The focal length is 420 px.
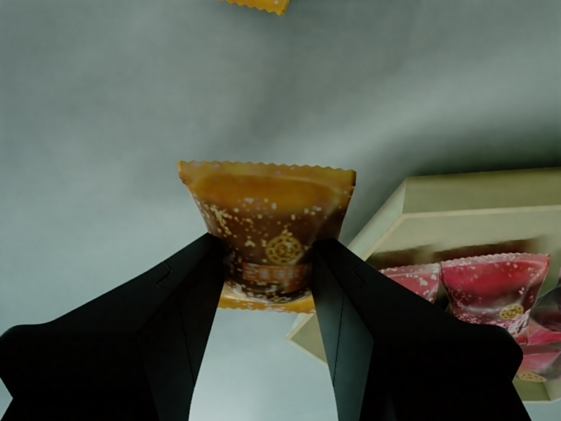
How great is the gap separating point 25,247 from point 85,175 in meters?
0.080

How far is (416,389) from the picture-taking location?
0.258 feet

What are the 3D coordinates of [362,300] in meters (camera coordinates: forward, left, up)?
(0.091, -0.018, -0.019)

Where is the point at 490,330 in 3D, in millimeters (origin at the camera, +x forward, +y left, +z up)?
(79, -39, -22)

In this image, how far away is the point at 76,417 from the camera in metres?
0.080

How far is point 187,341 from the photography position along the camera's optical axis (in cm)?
10.7

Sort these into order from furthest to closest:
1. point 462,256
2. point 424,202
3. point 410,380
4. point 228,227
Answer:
point 462,256 > point 424,202 > point 228,227 > point 410,380

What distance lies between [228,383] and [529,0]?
1.173 feet

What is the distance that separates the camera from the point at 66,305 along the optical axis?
294 millimetres

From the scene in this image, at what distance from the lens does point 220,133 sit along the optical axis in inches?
7.15

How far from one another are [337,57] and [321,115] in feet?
0.084

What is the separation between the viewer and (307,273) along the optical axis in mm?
136

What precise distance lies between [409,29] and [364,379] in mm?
117

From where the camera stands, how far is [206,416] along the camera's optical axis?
45.3 cm

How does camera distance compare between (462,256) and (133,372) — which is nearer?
(133,372)

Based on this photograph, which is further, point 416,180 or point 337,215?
point 416,180

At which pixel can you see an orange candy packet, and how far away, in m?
[280,213], 0.128 m

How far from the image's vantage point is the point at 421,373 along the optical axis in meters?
0.081
